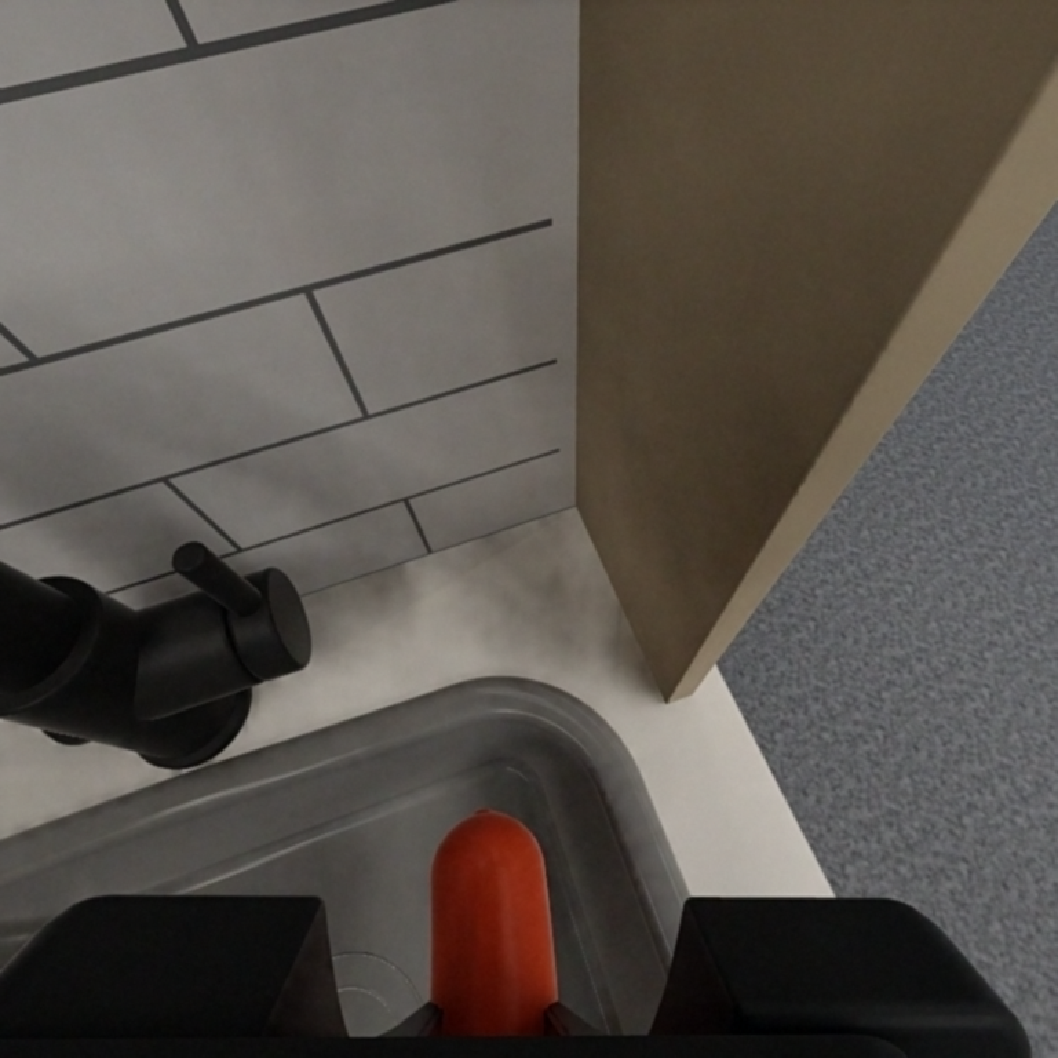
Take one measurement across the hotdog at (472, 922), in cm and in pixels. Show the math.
True span ≈ 2.6 cm
Opposite edges: (429, 922), (550, 922)
Span in pixels = 550 - 429 = 121 px
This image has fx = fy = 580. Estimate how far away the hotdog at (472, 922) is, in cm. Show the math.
Depth = focal length * true span / span in pixels = 580 * 2.6 / 121 = 12.5 cm
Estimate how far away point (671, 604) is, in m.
0.139
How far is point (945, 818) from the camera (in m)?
0.709
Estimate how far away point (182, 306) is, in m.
0.106
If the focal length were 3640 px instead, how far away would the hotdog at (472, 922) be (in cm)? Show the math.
Depth = focal length * true span / span in pixels = 3640 * 2.6 / 121 = 78.2 cm
